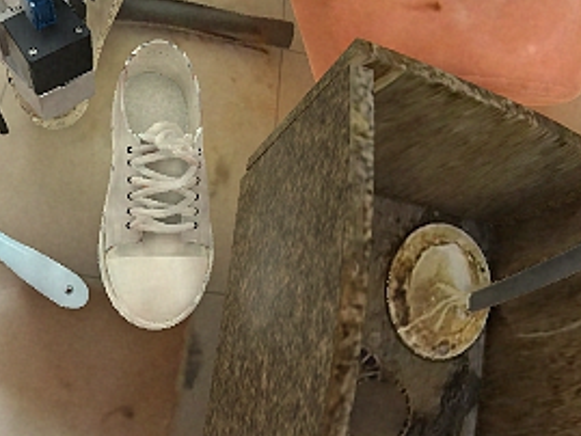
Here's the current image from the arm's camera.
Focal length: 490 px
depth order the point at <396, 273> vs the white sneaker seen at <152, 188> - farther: the point at <396, 273>
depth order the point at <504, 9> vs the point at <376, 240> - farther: the point at <376, 240>
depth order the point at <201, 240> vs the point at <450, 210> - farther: the point at <450, 210>
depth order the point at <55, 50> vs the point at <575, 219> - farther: the point at <575, 219>
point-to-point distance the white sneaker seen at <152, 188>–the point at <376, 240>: 25.9 cm
